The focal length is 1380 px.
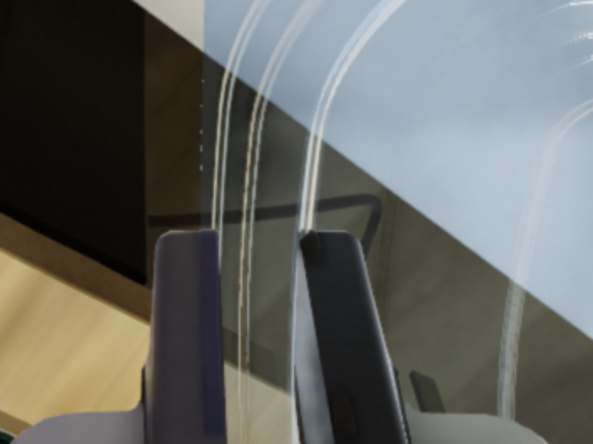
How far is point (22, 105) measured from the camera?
659 millimetres

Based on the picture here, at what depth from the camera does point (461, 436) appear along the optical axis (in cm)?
11.7

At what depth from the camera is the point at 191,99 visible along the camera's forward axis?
127.9cm

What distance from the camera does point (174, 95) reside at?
127.6 centimetres

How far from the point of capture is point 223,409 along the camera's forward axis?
115 millimetres

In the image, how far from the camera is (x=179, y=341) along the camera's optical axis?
0.123m

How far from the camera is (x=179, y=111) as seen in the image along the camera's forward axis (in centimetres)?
128.4

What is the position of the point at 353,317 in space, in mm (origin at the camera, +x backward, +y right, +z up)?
(-127, 5, -9)

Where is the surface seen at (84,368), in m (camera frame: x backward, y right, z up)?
(-0.541, -0.084, -0.058)

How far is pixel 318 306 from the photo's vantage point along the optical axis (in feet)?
0.422

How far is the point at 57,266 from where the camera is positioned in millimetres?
526

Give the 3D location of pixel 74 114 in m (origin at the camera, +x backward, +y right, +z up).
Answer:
(-0.687, -0.111, 0.054)
